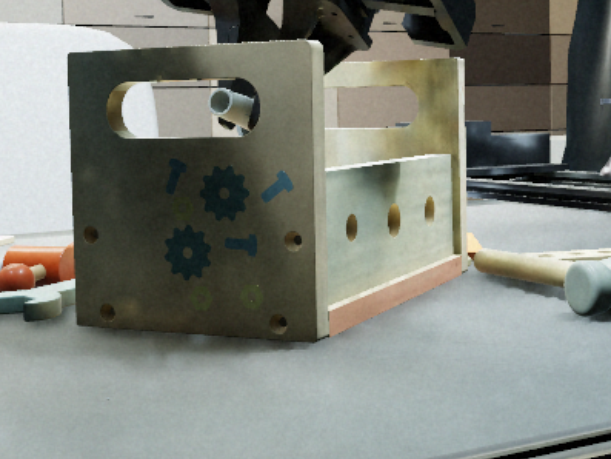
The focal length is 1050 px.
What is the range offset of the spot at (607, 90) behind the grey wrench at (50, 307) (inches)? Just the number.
30.4
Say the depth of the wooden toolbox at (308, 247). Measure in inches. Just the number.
17.4
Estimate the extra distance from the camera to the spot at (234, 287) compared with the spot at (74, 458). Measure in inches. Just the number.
6.0
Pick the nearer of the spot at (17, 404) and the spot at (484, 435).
spot at (484, 435)
